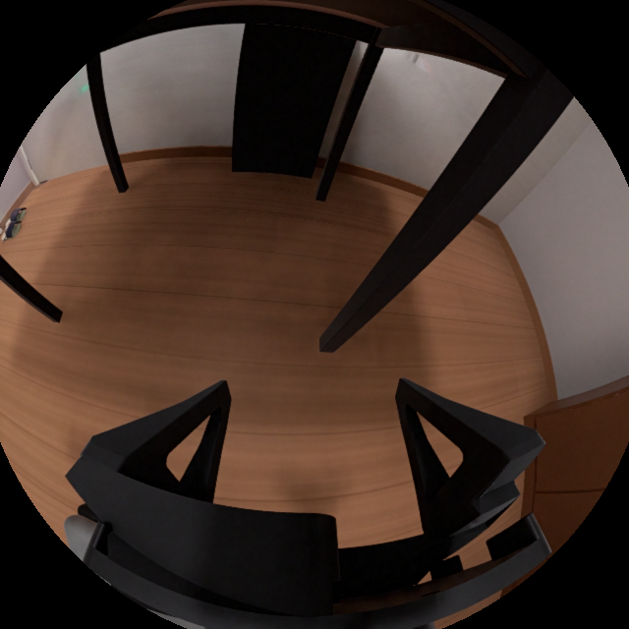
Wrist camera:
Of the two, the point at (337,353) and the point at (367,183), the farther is the point at (367,183).
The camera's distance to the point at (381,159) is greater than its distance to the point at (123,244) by 38.5 cm.
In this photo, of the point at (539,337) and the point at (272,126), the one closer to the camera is the point at (272,126).
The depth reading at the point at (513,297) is 108.1 cm.
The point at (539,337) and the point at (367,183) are 143.9 cm apart.
